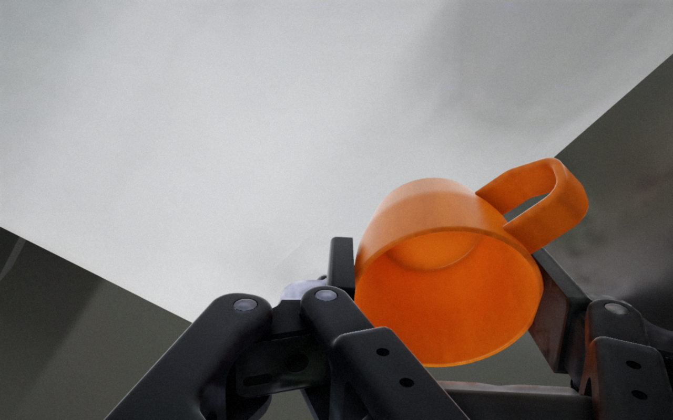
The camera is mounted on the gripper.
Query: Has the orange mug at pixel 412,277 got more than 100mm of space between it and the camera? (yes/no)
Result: yes
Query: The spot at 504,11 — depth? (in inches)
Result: 9.2
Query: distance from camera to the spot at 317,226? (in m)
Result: 0.303
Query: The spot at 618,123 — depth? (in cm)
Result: 105.8
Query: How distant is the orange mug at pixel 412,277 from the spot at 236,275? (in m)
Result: 0.164
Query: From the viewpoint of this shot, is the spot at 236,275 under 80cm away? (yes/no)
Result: yes
